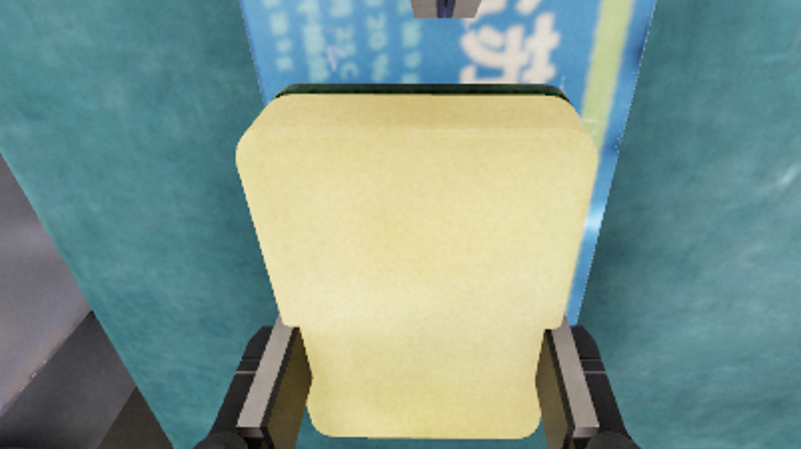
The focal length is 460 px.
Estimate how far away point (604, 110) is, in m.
0.125
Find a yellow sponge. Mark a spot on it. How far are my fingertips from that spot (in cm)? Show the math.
Where the fingertips would meet: at (423, 330), depth ≈ 13.3 cm
Yellow sponge: at (362, 218), depth ≈ 9.9 cm
Ahead = object depth - fingertip depth = 9.9 - 13.3 = -3.4 cm
Right of the fingertips ≈ -1.2 cm
Down from the fingertips ≈ -3.2 cm
Total distance = √(ahead² + right² + down²) = √((-3.4)² + (-1.2)² + (-3.2)²) = 4.8 cm
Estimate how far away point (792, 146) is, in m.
0.212
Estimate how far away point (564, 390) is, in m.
0.104
